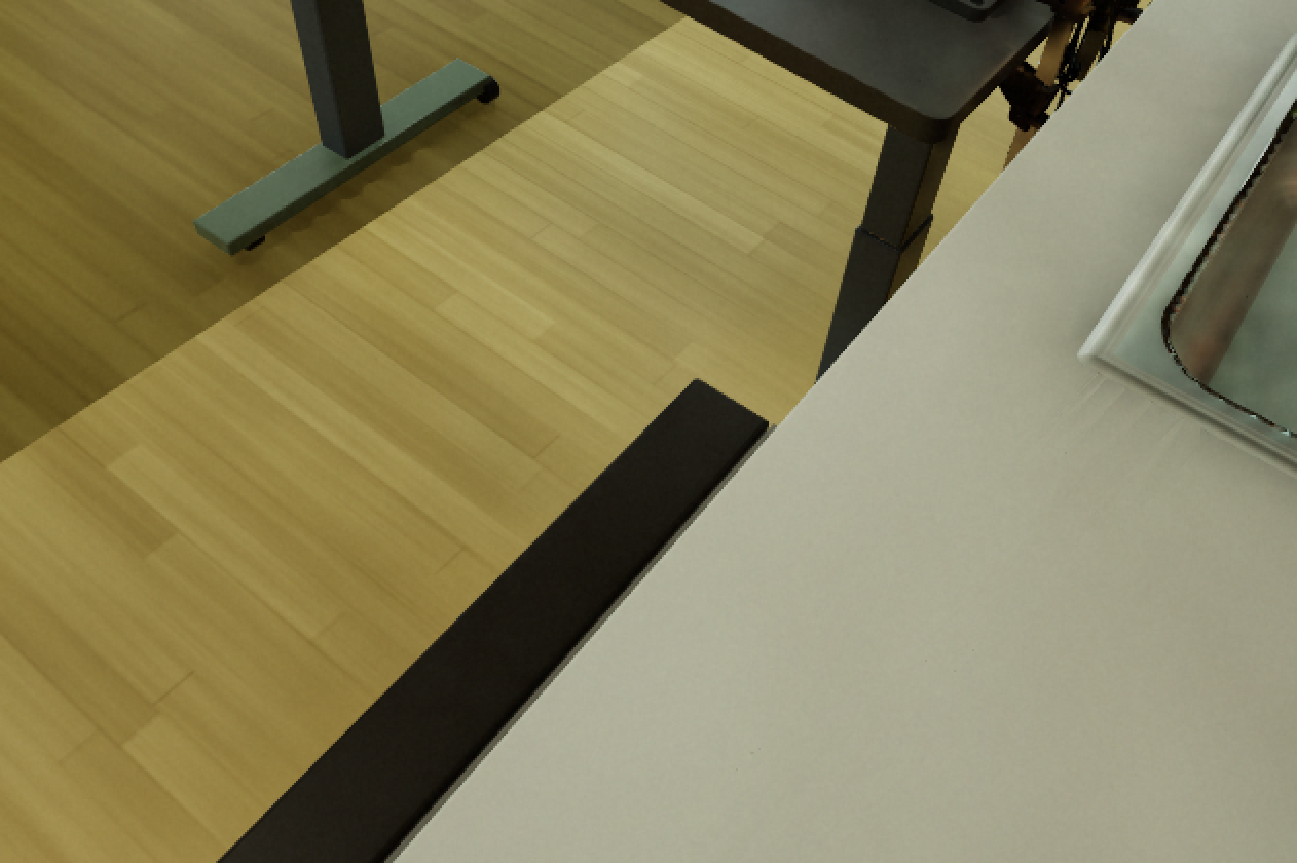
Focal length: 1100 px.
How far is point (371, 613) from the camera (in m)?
1.449
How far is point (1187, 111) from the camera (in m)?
0.839
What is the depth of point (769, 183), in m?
2.076
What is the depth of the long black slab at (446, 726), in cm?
53.5
